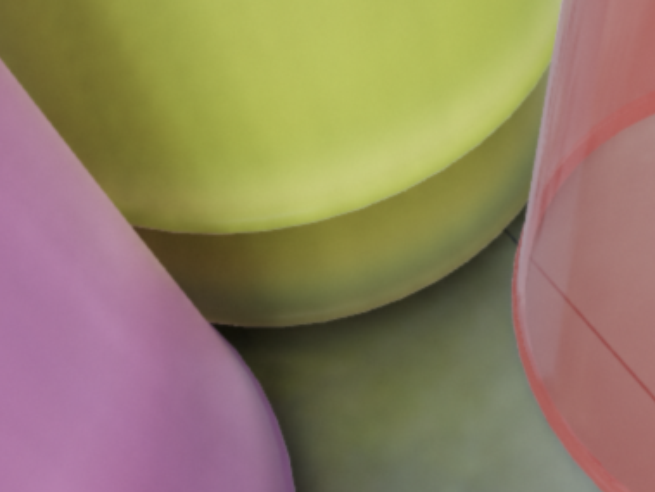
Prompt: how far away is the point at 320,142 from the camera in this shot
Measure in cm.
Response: 9.8 centimetres

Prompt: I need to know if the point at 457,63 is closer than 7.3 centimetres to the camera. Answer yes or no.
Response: no

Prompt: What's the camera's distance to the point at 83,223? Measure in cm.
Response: 7.4 centimetres

